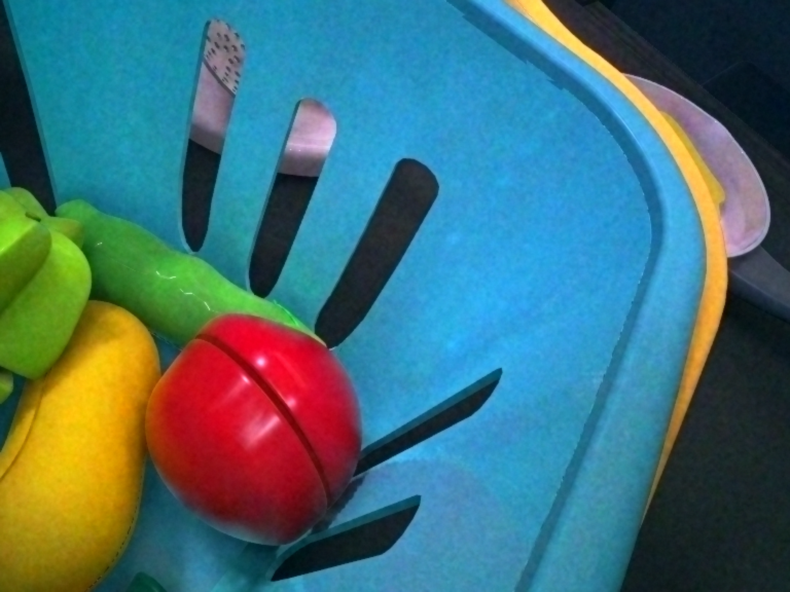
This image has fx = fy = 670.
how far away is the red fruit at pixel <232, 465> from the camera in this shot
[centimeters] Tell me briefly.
I'd estimate 14.7 cm.
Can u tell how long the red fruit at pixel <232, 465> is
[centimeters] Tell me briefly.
I'd guess 5.0 cm.
